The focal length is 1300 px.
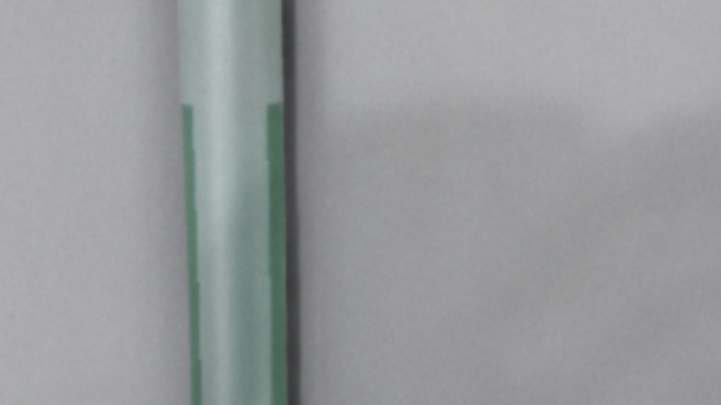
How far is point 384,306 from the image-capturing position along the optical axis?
0.458 feet

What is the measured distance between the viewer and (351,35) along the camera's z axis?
5.29 inches

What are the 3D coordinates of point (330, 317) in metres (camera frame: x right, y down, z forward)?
(-0.003, 0.012, 0.140)

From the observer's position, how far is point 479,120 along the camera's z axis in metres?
0.136

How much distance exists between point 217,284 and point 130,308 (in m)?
0.015

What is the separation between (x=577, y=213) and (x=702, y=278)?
0.015 m

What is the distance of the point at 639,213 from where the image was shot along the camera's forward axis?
0.138m

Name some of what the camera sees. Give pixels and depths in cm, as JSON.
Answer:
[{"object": "green marker", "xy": [252, 349], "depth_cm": 13.0}]

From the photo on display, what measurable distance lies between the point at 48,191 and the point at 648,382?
0.068m

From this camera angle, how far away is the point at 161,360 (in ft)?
0.460

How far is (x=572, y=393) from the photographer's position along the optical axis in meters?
0.141

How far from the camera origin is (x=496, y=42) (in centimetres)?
13.5

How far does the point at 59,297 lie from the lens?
13.9 cm

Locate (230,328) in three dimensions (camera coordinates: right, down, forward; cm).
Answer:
(-1.3, 1.2, 12.9)

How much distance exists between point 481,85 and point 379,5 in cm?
1.3
